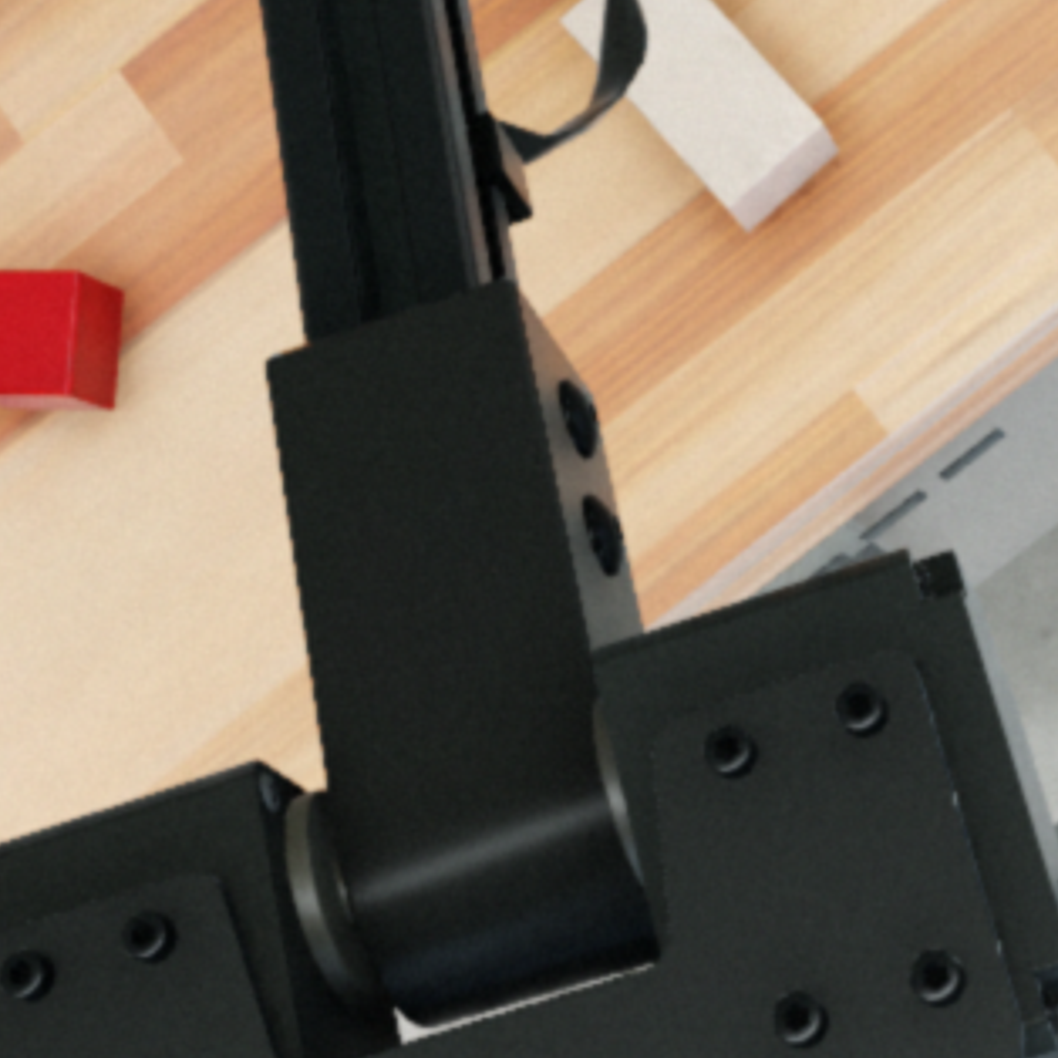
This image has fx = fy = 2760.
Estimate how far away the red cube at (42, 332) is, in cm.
66.5
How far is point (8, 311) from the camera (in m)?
0.664
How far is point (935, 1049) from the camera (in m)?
0.226
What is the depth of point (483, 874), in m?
0.256
